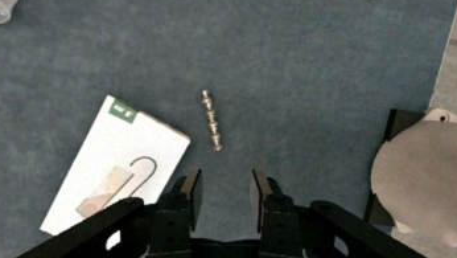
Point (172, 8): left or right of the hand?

left

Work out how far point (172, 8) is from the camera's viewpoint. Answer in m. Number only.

0.304

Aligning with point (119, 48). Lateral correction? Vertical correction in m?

left 0.133 / up 0.100

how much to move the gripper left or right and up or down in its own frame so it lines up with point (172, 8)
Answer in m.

left 0.068 / up 0.146

